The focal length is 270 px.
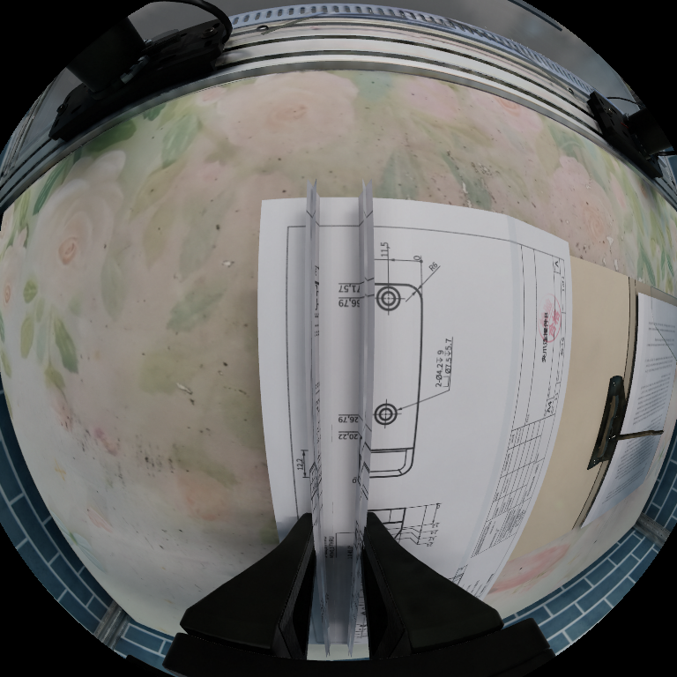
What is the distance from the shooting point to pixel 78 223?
4.84 inches

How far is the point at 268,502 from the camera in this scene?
149 millimetres

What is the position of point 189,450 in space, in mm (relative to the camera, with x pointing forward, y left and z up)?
(144, 97, -73)

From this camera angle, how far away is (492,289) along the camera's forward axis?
0.283 ft

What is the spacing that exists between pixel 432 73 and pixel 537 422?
0.846ft

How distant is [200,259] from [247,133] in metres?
0.088

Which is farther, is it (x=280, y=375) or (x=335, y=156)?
(x=335, y=156)

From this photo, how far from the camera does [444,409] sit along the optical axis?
9.0cm

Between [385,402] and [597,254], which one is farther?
[597,254]

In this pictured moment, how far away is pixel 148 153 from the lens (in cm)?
12.2

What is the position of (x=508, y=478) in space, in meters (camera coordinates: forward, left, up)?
(0.097, -0.082, -0.067)

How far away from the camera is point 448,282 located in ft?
0.283

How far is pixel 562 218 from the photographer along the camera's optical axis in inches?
5.55

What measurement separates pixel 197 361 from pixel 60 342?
14.5 centimetres

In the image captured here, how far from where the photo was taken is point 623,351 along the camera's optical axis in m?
0.154

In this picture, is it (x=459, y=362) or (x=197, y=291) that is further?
(x=197, y=291)

